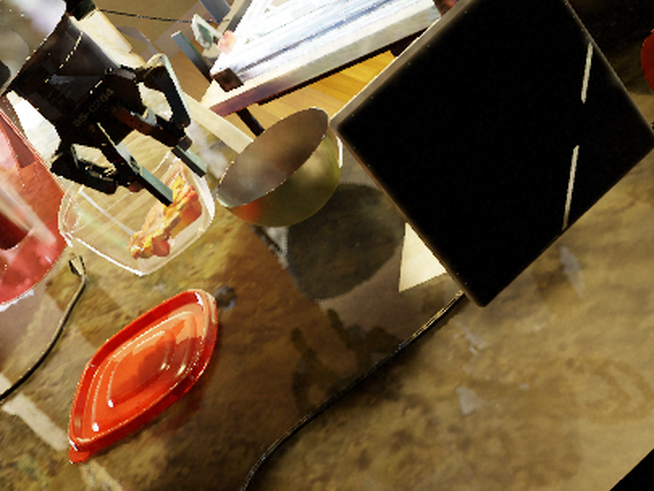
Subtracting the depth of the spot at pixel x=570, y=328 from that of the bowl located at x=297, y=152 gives fifteen inches.
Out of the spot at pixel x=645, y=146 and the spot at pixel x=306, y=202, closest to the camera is the spot at pixel x=645, y=146.
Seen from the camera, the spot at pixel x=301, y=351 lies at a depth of thirty-seven inches.
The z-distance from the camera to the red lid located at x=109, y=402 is forty-two inches.
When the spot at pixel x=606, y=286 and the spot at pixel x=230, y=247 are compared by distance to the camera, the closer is the spot at pixel x=606, y=286.
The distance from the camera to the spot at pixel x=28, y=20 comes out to thirty-seven inches.
